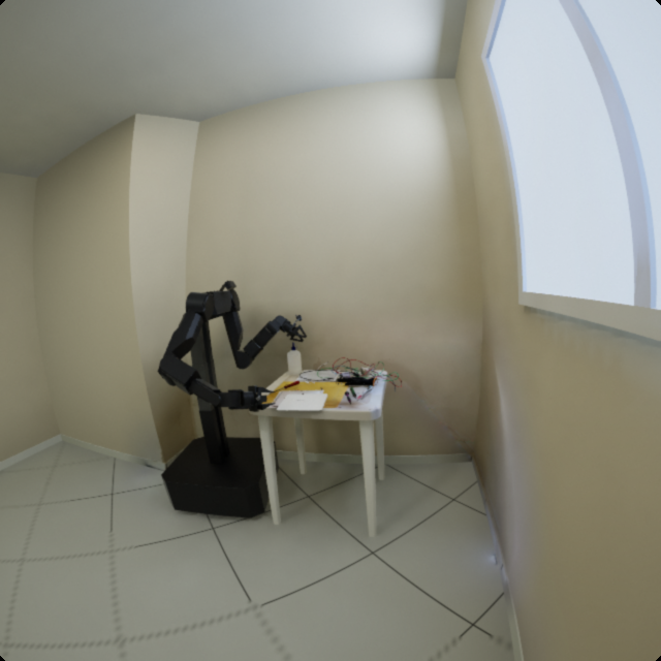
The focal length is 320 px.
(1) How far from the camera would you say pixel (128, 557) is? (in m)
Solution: about 1.10 metres
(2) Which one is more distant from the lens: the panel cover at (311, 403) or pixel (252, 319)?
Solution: pixel (252, 319)
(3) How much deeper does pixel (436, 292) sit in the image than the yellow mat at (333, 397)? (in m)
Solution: about 0.40 metres
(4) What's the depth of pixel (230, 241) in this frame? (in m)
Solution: about 2.04 metres
